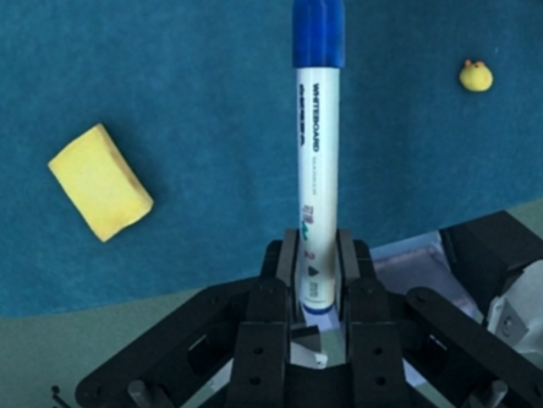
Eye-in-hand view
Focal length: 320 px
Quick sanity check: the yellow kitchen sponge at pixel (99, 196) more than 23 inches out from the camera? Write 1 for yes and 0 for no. 0
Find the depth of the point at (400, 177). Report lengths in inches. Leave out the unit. 12.9
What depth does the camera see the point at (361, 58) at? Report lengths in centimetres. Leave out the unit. 26.6
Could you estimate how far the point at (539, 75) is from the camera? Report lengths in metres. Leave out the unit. 0.281
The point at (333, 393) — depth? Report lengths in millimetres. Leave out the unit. 66
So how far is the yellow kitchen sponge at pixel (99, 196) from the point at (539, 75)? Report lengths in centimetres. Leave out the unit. 51.8
